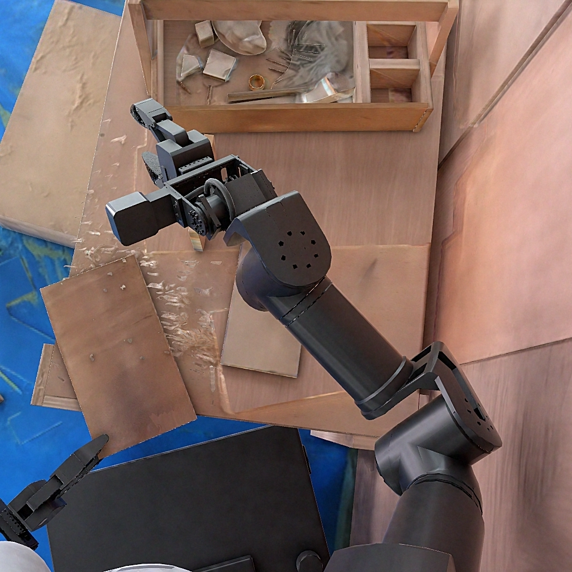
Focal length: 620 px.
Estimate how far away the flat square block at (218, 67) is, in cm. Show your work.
Physical span ≈ 5.1 cm
Opposite edges: (214, 78), (224, 53)
Span in the image = √((224 − 214)² + (78 − 53)²) = 27 px
Distance from the camera = focal length × physical span / span in the image = 620 × 5.1 / 27 = 117.1 cm
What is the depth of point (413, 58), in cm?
112.5
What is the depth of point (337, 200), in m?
1.106
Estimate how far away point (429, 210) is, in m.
1.113
